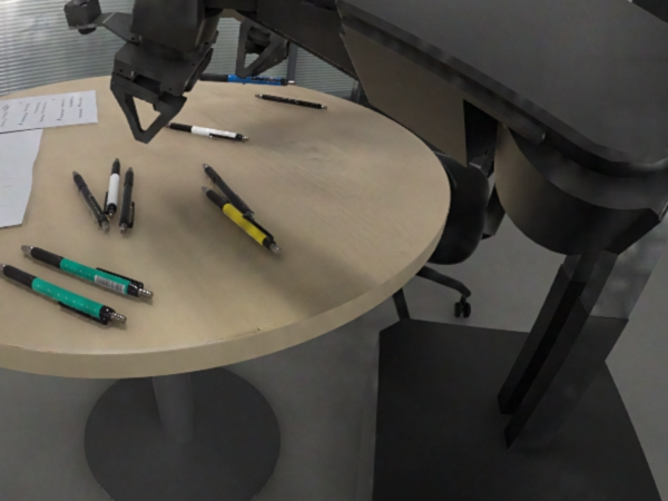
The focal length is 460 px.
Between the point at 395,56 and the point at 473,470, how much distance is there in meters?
0.795

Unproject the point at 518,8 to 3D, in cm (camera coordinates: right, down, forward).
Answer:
(7.8, -9.9, 16.4)

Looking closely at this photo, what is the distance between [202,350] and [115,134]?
0.443 metres

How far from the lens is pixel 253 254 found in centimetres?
40.7

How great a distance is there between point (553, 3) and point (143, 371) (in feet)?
1.066

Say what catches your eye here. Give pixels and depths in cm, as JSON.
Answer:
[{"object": "green writing instrument", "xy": [110, 276], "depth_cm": 33.2}, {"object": "green writing utensil", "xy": [78, 303], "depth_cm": 30.3}]

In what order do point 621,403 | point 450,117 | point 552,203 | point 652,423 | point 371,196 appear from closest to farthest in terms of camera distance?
point 552,203, point 450,117, point 371,196, point 621,403, point 652,423

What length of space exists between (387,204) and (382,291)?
15.3cm

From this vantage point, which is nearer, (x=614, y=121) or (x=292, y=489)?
(x=614, y=121)

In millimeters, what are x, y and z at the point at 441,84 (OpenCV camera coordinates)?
(46, -69, 182)

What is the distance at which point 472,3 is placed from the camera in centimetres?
17.0

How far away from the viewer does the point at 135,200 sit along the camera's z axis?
45.6cm

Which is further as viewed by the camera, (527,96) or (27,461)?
(27,461)

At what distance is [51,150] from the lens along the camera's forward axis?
534 millimetres

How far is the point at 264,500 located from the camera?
91.2 centimetres

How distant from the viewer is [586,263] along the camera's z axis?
682 millimetres

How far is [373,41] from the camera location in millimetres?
193

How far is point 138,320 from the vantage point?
1.033ft
